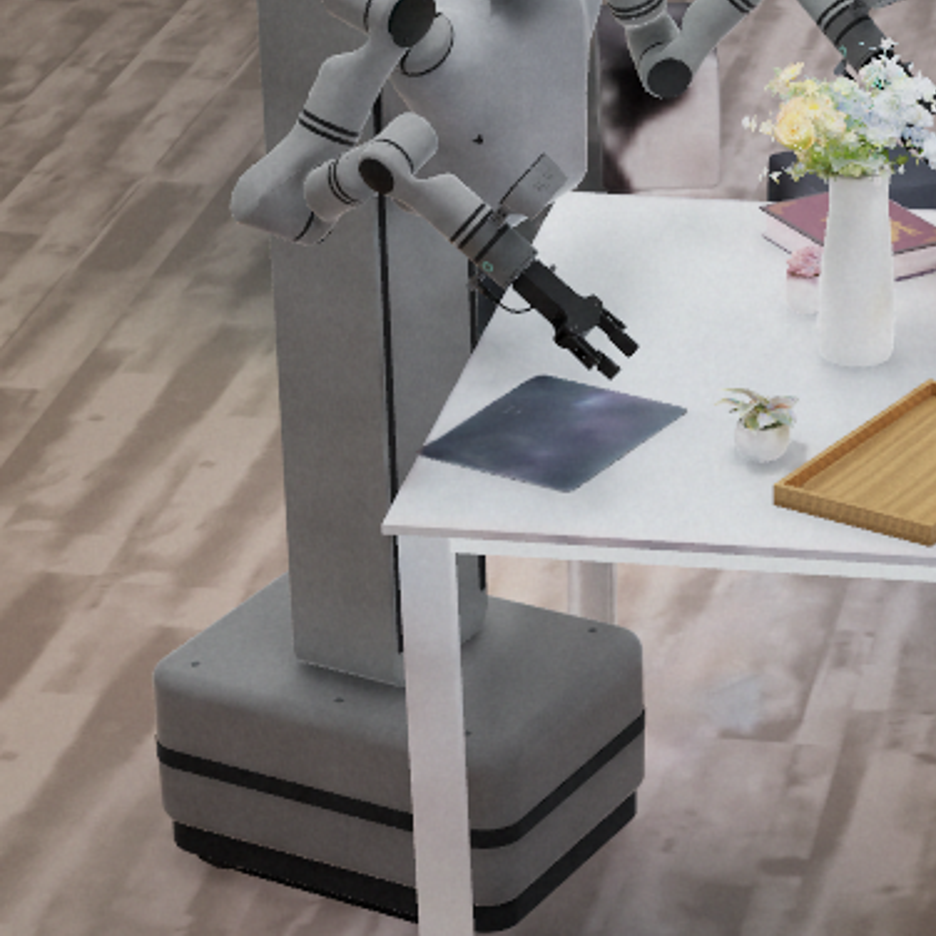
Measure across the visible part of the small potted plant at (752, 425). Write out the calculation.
True size ≈ 7.3 cm
Edge pixels: (748, 457), (758, 393)
Apparent size = √((758 − 748)² + (457 − 393)²) = 65 px
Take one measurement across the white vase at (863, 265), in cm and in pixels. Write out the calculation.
True size ≈ 8.5 cm
Edge pixels: (821, 265), (893, 265)
Apparent size = 893 − 821 = 72 px
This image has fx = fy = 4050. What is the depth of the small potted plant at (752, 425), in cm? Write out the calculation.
Distance = focal length × true size / apparent size = 4050 × 7.3 / 65 = 454.8 cm
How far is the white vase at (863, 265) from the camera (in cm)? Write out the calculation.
Distance = focal length × true size / apparent size = 4050 × 8.5 / 72 = 478.1 cm
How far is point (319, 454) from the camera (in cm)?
494.0
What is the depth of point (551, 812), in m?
5.018
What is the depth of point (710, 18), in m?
4.982
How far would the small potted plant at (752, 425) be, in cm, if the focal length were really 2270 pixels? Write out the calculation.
Distance = focal length × true size / apparent size = 2270 × 7.3 / 65 = 254.9 cm
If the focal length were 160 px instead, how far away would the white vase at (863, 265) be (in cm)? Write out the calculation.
Distance = focal length × true size / apparent size = 160 × 8.5 / 72 = 18.9 cm
